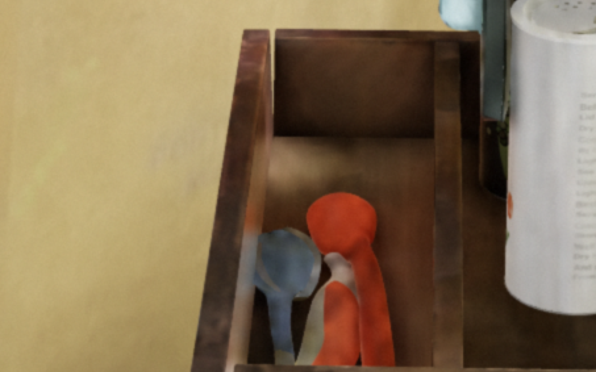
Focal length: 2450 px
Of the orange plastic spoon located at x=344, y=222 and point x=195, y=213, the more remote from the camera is point x=195, y=213.
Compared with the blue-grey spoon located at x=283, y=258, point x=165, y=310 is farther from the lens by 15.2 inches.
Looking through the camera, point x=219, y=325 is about 28.1 inches away.
